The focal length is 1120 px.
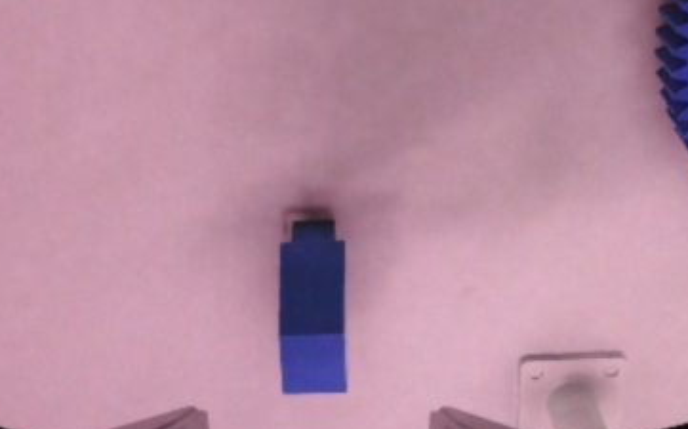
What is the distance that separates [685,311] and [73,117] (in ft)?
0.332

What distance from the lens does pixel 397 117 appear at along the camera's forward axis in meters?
0.167

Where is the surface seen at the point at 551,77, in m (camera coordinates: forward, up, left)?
(0.164, 0.020, -0.030)

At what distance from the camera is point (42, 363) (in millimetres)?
187

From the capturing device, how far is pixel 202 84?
0.164m

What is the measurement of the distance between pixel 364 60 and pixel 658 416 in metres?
0.081

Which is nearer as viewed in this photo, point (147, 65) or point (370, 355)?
point (147, 65)

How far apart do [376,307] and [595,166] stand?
41 mm

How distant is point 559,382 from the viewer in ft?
0.611

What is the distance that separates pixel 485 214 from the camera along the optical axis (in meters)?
0.174

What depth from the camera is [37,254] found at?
0.581 ft

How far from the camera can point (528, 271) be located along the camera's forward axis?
17.9 centimetres

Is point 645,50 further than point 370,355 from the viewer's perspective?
No

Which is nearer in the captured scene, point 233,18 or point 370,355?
point 233,18

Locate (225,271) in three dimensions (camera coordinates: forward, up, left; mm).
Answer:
(179, -9, 19)

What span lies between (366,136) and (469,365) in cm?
4.5

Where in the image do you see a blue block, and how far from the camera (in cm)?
(324, 300), 15.7 cm

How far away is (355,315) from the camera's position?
18.2 cm
